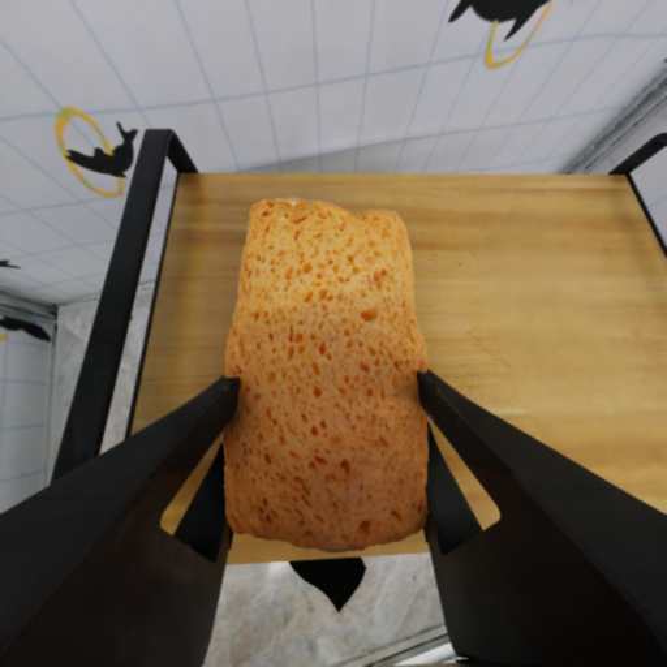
Q: At what distance from the camera does the orange cleaning sponge at [344, 309] appear in inches?
A: roughly 3.0 inches
Q: What's the range from the camera to point [68, 426] in inches?
A: roughly 3.1 inches
Q: How far away from the viewer does point [279, 598] sit in inches?
A: roughly 14.1 inches
Q: Which of point [356, 632] and point [649, 438] is at the greater distance from the camera?
A: point [356, 632]
